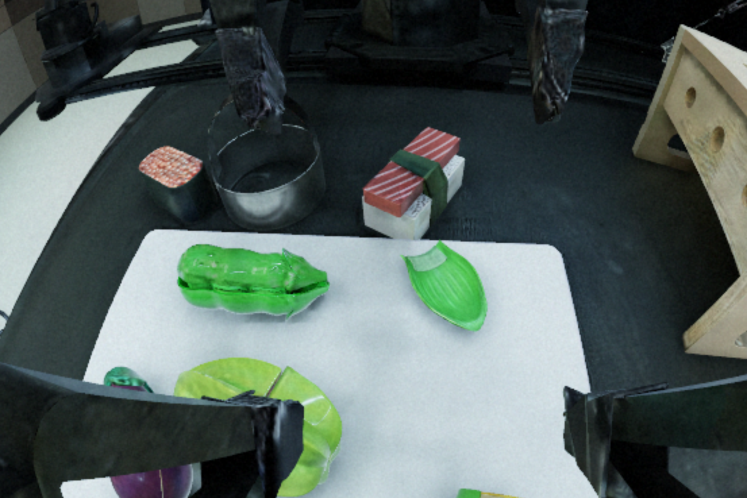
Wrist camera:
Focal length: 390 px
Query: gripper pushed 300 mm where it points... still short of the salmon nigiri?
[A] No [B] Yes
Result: A
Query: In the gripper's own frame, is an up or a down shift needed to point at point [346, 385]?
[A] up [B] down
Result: B
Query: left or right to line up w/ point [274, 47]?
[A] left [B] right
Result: A
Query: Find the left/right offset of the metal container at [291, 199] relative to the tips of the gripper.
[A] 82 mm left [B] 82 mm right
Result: A
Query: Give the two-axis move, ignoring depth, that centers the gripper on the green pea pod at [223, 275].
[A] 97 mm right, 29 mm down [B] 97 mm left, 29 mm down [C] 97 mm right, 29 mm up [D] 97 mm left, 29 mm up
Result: D
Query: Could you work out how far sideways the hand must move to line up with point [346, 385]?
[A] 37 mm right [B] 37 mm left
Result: B
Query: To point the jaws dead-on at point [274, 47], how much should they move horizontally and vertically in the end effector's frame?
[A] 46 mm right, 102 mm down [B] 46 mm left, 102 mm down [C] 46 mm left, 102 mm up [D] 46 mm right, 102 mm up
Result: C
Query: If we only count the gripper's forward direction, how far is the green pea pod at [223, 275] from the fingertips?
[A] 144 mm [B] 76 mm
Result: B
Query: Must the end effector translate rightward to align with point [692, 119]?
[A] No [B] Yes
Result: B
